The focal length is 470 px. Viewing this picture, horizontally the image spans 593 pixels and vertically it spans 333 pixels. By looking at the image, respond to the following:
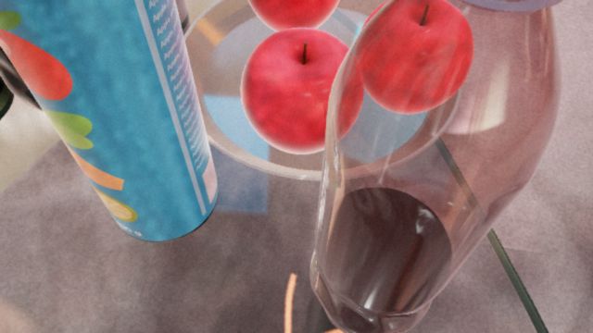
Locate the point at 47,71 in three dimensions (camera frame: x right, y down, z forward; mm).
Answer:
(-88, -33, 165)

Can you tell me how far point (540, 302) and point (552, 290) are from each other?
0.094ft

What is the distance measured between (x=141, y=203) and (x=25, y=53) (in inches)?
3.97

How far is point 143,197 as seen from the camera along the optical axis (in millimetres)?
238

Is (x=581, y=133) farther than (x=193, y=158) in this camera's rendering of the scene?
Yes

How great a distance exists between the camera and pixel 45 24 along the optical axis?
5.81 inches

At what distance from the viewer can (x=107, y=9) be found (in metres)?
0.15

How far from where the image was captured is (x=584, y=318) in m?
0.65

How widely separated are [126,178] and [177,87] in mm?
54

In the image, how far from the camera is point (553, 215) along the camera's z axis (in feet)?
2.43

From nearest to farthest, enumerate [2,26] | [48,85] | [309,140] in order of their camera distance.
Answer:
[2,26] < [48,85] < [309,140]

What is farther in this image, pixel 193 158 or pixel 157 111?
pixel 193 158

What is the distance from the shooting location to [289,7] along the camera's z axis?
13.18 inches

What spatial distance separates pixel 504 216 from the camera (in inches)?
29.03

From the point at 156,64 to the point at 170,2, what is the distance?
2.4cm

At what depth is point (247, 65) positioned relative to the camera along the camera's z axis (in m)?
0.28

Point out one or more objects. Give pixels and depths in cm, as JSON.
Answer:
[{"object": "plastic bottle", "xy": [473, 96], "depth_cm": 10.2}]

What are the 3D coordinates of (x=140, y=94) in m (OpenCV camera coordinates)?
(-0.061, -0.028, 0.184)
